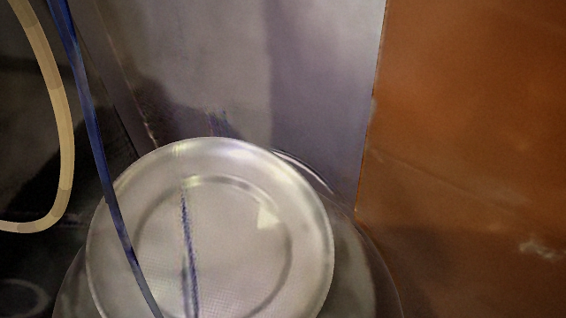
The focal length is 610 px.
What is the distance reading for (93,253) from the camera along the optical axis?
1.761 ft

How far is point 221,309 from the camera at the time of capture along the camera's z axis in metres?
0.528

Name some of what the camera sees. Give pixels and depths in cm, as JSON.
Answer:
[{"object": "beige cable", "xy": [46, 62], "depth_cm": 29.7}]

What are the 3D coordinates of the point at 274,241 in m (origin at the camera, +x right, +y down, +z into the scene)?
(-0.008, 0.076, 0.560)

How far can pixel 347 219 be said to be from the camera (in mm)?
676

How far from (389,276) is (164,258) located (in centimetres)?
25.8

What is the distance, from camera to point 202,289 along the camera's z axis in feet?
1.766

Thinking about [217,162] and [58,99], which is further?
[217,162]

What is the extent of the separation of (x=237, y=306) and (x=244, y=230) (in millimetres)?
73

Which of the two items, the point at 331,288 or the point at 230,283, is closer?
the point at 230,283

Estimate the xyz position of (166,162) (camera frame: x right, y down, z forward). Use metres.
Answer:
(-0.112, 0.004, 0.587)

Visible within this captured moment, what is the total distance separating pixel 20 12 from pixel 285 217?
0.340 metres

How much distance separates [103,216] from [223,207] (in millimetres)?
109

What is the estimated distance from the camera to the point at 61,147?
332 mm

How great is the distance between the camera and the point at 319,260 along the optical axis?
1.740 feet

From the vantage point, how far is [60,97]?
31.1 cm

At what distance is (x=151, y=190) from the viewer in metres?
0.582

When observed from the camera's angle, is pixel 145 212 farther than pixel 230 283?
Yes
